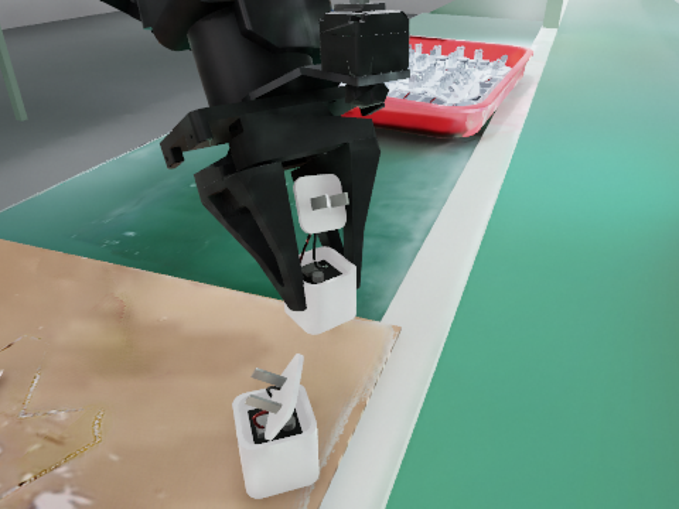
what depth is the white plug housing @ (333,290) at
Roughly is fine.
28 cm

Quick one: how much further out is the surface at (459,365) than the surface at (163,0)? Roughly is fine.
6 cm

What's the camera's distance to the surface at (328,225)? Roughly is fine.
27 cm

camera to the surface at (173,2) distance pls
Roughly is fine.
25 cm

